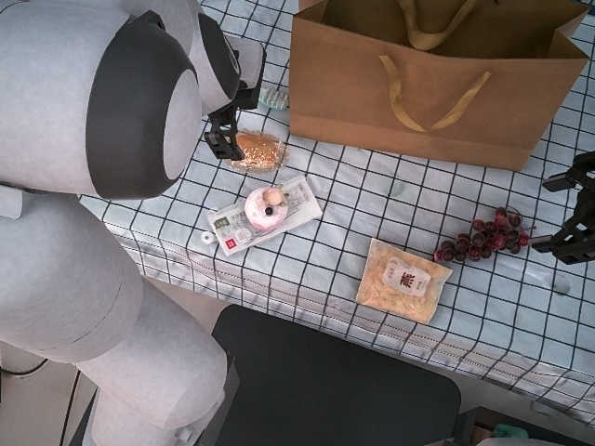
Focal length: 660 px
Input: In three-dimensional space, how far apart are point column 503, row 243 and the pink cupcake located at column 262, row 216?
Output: 38.3 cm
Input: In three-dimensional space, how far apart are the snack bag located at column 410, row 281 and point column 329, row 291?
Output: 12.8 cm
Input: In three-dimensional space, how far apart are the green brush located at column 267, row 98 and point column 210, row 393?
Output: 65.7 cm
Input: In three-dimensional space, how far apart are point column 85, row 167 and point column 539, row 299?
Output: 86.1 cm
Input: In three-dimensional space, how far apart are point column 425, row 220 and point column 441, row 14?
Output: 32.7 cm
